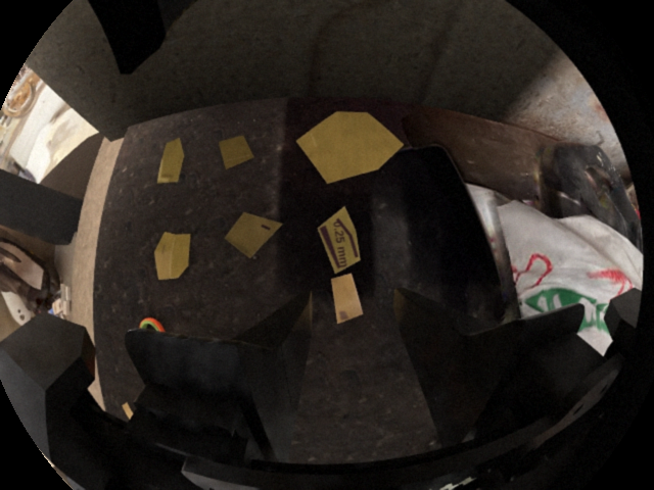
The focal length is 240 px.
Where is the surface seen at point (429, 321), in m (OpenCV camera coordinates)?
(0.034, 0.025, 0.073)

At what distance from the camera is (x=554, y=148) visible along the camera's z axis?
0.166m

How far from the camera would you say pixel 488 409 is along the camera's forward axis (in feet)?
0.140

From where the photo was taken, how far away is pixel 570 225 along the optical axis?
10.1cm

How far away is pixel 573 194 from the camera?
147 mm

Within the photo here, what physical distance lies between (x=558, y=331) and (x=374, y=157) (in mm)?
167

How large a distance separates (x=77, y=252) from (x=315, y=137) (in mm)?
415

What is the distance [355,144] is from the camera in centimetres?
17.9

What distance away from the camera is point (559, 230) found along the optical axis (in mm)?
101

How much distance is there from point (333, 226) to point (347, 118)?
96 millimetres

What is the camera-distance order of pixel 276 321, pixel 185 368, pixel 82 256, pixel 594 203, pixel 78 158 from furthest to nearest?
pixel 78 158 > pixel 82 256 > pixel 594 203 > pixel 276 321 > pixel 185 368

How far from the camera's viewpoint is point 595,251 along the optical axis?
0.086 metres

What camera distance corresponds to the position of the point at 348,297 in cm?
15.6

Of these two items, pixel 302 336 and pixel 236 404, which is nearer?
pixel 236 404

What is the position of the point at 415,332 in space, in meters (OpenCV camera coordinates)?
(0.033, 0.033, 0.084)

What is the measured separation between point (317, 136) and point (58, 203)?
0.460 m

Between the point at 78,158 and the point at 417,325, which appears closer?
the point at 417,325
